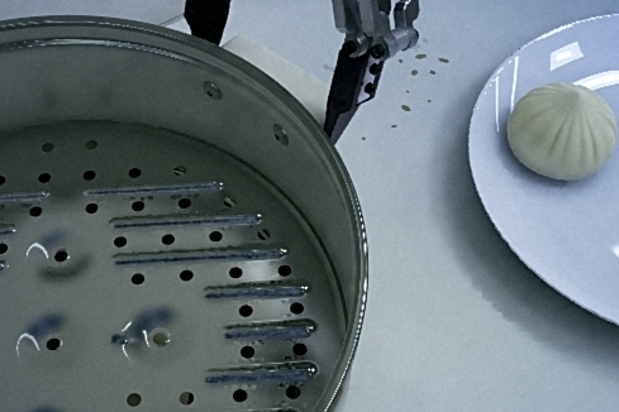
In this image, the depth of the silver steamer @ (182, 96) is roughly 19.7 inches.
The steamed baozi @ (574, 140) has a width of 3.0 inches.
The 3D distance between the silver steamer @ (182, 96) and the steamed baozi @ (574, 140) comes to 12.3 inches.
